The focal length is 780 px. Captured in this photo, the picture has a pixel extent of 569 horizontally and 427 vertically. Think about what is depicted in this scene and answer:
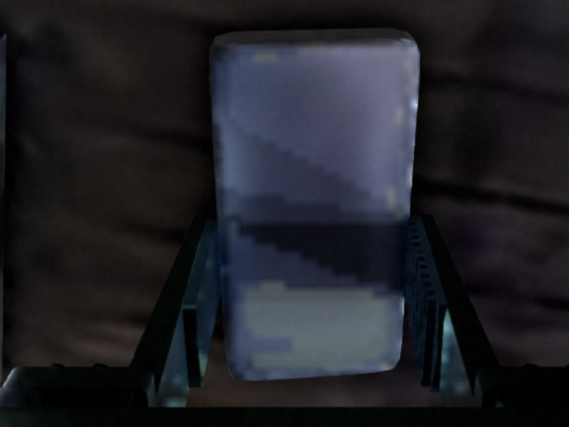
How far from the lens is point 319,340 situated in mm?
225

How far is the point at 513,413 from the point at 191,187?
0.411ft

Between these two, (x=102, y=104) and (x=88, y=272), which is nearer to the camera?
(x=102, y=104)

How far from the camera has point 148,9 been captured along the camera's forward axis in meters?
0.20

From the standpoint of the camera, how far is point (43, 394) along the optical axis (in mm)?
136

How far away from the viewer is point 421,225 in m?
0.21

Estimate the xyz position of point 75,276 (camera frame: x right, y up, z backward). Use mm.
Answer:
(-63, -19, -238)

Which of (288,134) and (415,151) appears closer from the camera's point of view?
(288,134)

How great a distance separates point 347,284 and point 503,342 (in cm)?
7.1

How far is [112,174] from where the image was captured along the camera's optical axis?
0.22 metres

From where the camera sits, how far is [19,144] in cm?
21.7

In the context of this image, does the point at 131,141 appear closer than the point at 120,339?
Yes

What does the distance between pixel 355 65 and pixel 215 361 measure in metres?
0.11

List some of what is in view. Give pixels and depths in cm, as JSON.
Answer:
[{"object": "rounded rectangular block", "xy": [309, 121], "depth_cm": 19.5}]

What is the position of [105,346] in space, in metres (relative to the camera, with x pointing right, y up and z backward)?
(-0.057, -0.042, -0.250)

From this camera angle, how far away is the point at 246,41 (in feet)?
0.61

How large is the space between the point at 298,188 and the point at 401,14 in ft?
0.17

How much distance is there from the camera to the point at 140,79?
0.689ft
